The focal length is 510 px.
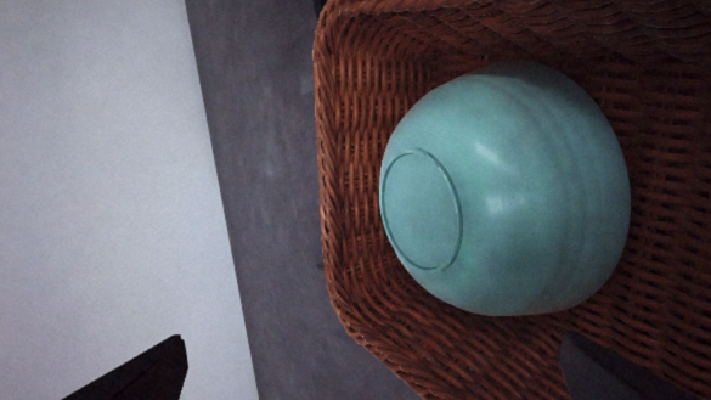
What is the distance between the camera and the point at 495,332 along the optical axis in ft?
0.847

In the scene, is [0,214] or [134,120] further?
[134,120]

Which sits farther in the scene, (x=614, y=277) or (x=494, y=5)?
(x=614, y=277)

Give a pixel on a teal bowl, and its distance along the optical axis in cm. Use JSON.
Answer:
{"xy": [464, 201], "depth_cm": 19.6}

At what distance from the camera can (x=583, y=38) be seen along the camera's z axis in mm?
187

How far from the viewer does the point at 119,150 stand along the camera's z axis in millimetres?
642

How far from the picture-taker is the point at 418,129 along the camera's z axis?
0.711ft

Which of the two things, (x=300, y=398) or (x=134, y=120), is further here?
(x=134, y=120)

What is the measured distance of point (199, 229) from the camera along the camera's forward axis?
691 mm

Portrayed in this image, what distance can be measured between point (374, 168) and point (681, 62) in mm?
165

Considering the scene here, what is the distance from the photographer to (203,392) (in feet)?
2.267

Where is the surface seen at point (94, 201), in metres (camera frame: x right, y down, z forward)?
(-0.318, 0.001, 0.626)

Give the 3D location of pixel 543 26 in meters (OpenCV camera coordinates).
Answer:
(0.069, -0.064, 0.189)

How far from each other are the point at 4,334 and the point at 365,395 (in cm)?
42.3

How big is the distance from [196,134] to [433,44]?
1.628 ft

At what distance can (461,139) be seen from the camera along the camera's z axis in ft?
0.653

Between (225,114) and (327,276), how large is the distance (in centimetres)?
37.1

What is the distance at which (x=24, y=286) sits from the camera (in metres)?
0.589
